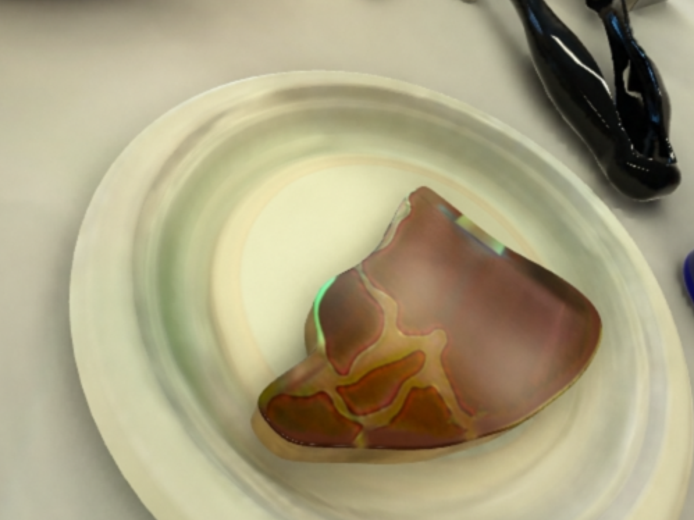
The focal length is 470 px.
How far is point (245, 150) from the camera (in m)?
0.129
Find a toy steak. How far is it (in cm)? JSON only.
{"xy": [423, 383], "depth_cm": 9.6}
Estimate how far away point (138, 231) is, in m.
0.095
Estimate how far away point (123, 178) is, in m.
0.099
